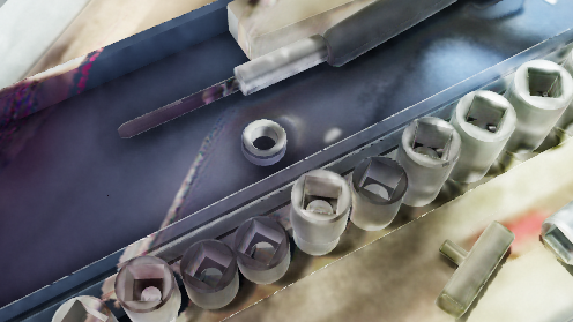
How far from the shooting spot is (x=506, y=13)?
1.127 feet

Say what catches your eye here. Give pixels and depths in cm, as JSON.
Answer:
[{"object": "black handled driver", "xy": [378, 13], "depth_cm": 31.6}]

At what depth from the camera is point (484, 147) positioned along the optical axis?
269 millimetres

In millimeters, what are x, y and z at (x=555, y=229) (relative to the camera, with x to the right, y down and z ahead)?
(105, 27, 272)

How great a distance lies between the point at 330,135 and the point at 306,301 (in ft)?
0.27

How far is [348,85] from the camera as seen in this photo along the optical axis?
321mm

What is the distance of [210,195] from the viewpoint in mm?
293

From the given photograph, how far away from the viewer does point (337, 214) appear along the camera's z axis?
249mm

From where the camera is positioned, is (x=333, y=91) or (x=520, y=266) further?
(x=333, y=91)

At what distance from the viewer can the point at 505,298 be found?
0.26 metres

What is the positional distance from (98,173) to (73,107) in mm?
36

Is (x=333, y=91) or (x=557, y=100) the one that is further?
(x=333, y=91)

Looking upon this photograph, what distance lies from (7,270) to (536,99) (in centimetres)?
22.0

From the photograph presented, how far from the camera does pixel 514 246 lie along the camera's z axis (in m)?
0.27

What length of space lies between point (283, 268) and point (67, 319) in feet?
0.26

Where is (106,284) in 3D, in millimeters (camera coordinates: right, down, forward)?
(-65, 45, 253)

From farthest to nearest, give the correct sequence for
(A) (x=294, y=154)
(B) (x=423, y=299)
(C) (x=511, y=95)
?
1. (A) (x=294, y=154)
2. (C) (x=511, y=95)
3. (B) (x=423, y=299)

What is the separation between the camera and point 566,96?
0.28m
